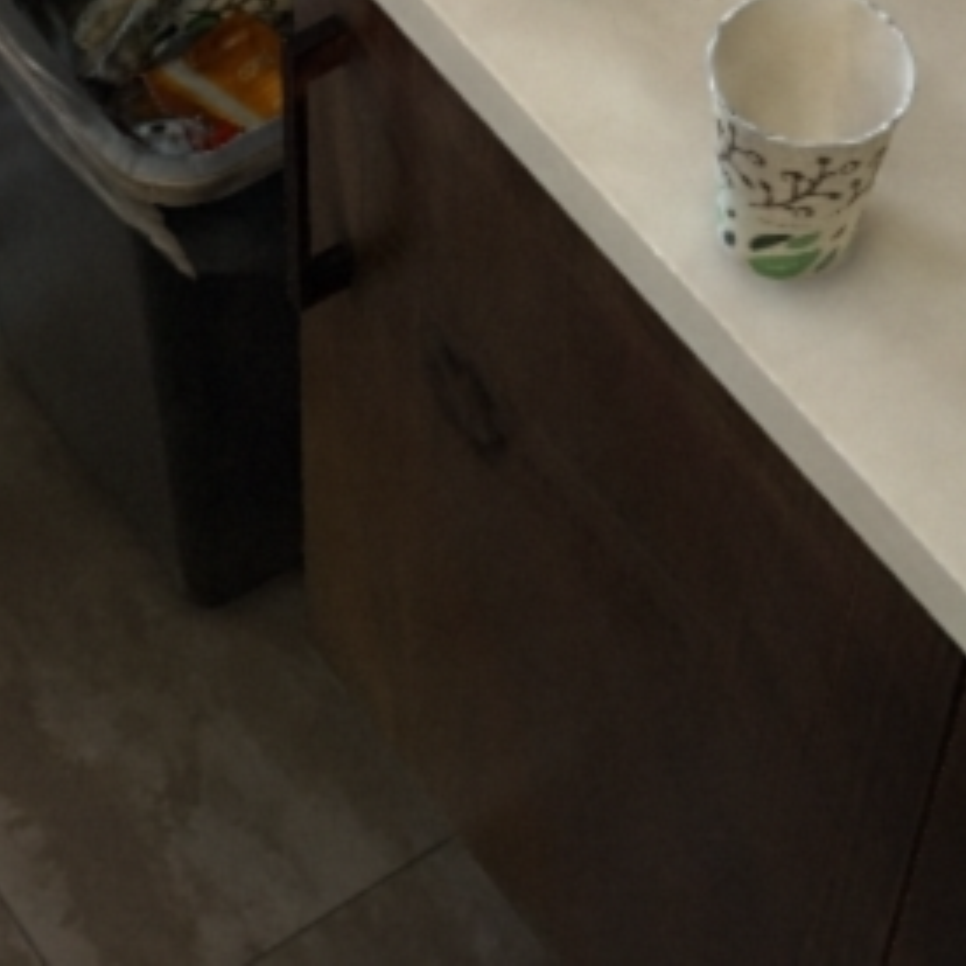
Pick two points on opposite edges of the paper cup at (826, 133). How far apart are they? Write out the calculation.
True span ≈ 7.5 cm
Edge pixels: (714, 133), (891, 133)
Span in pixels = 891 - 714 = 177 px
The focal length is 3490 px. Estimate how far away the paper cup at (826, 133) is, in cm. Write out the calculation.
Depth = focal length × true span / span in pixels = 3490 × 7.5 / 177 = 147.9 cm
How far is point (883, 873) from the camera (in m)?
1.668
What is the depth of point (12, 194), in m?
2.283
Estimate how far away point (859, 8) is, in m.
1.485
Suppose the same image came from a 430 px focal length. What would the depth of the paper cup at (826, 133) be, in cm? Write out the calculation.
Depth = focal length × true span / span in pixels = 430 × 7.5 / 177 = 18.2 cm
